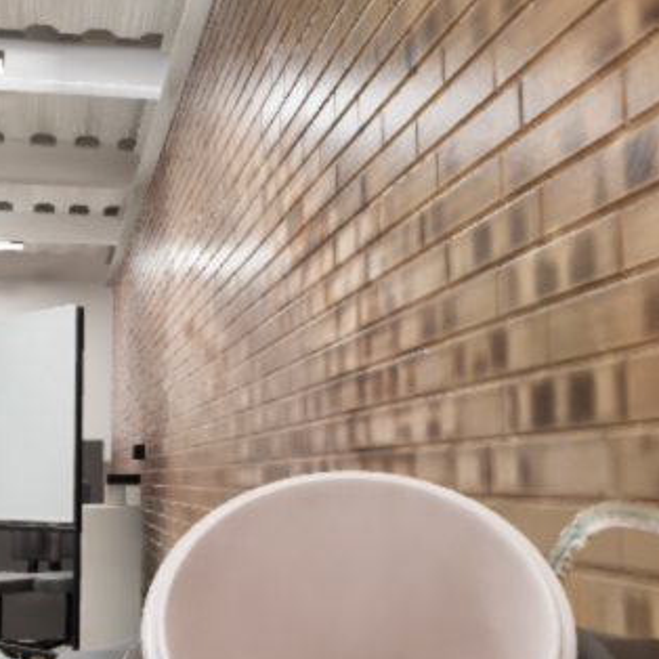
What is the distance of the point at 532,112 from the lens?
1083mm

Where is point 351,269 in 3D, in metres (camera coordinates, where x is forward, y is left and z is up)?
(1.707, -0.034, 0.093)

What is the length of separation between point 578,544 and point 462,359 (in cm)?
50.5

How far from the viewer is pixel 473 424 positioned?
1213 millimetres

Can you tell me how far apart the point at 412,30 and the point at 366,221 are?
29.9 centimetres

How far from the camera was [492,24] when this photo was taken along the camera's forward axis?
1.184 metres

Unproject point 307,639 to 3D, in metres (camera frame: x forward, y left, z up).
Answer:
(0.265, 0.005, -0.076)

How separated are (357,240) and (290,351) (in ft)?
1.631

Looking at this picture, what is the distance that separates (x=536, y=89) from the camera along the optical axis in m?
1.075

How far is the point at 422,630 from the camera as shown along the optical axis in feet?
0.850

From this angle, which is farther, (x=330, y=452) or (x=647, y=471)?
(x=330, y=452)

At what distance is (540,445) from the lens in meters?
1.050

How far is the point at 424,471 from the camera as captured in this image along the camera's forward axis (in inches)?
53.65

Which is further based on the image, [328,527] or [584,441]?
[584,441]

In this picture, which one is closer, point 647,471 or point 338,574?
point 338,574

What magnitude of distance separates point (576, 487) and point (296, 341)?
3.721 feet

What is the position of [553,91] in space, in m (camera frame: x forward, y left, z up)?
(1.039, -0.210, 0.224)

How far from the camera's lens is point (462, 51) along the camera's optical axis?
126.6 centimetres

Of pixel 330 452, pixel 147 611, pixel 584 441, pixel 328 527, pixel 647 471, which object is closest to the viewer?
pixel 147 611

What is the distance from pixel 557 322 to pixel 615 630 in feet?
0.924

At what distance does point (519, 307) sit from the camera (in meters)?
1.102

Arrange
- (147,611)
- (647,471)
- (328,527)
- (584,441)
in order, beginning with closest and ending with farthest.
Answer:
(147,611) < (328,527) < (647,471) < (584,441)

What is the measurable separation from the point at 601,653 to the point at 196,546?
0.270 ft
